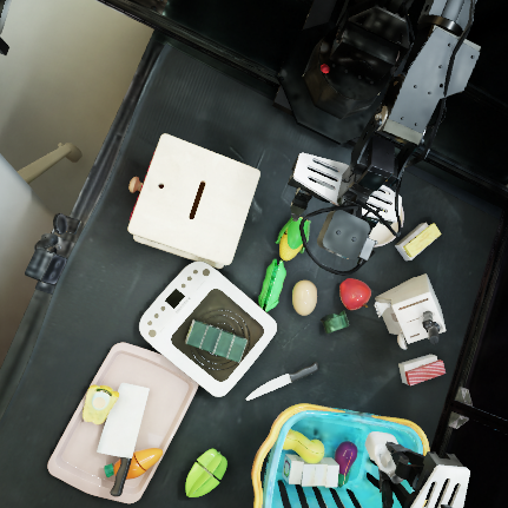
**Question:** If I drew a straight line from the green vegetable at pixel <272, 272> to the white box at pixel <211, 190>, how long would it be (centimeters)? A rough figure will do.
**Answer:** 18 cm

**Question:** Set the gripper width for the white box at pixel <211, 190>: how wide is it (centimeters)? A rough figure will do.
**Answer:** 18 cm

**Question:** depth of the toy produce at pixel <294, 440>
[centimeters] A rough figure will do.
**Answer:** 76 cm

**Question:** hey which is further back, the white box at pixel <211, 190> or the green vegetable at pixel <272, 272>
**Answer:** The green vegetable

